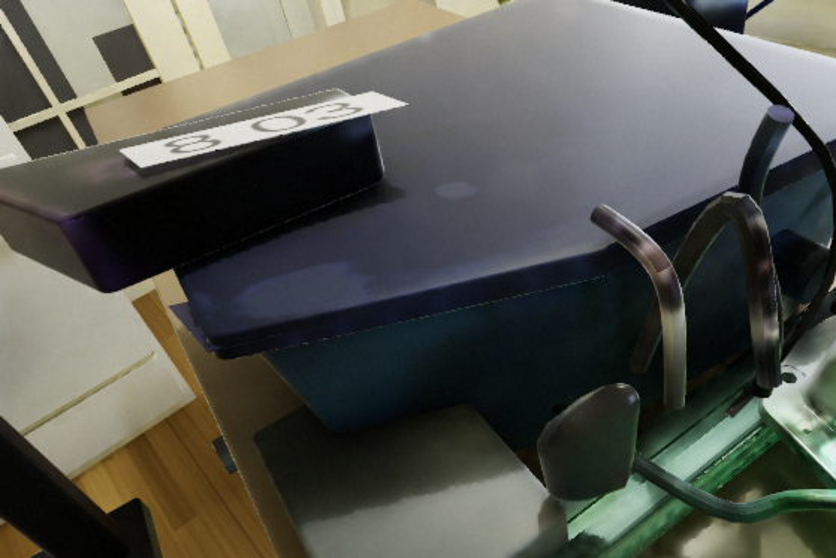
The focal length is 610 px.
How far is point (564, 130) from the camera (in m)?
0.357
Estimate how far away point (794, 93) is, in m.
0.352
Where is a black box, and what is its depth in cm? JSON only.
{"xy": [87, 210], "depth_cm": 27.2}
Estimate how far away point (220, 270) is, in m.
0.297
